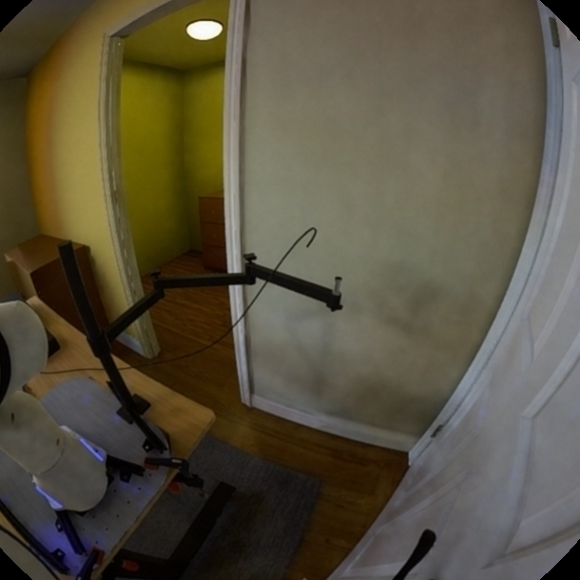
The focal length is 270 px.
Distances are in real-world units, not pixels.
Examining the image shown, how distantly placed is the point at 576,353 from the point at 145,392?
85.9 centimetres

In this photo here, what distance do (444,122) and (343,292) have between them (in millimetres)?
623

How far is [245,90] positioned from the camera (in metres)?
0.671

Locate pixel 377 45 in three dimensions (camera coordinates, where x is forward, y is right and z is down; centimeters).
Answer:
(47.9, 24.4, -67.0)

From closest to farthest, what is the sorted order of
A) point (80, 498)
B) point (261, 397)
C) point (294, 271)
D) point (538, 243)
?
point (80, 498) → point (538, 243) → point (294, 271) → point (261, 397)

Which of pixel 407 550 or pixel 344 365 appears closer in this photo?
pixel 407 550

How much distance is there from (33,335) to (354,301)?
854mm

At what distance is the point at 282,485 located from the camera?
1009mm

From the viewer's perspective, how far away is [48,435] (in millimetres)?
231

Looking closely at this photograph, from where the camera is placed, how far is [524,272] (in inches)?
21.97

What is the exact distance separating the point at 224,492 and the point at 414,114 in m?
1.526

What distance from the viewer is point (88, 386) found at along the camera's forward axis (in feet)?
1.810

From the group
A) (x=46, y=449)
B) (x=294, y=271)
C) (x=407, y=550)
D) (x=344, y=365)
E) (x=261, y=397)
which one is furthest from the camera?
(x=261, y=397)

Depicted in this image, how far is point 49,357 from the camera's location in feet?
2.013

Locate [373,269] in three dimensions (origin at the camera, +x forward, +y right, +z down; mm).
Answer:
(805, 262, -64)

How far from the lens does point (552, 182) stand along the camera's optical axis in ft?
1.335

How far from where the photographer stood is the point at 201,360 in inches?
67.46

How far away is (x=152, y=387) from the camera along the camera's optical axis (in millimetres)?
600

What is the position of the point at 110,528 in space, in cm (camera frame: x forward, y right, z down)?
(26.6, -33.0, 44.3)

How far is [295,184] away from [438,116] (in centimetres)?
47.7

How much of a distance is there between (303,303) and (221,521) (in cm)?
103.1

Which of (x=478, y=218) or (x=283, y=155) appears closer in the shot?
(x=478, y=218)

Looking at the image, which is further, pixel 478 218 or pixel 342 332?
pixel 342 332
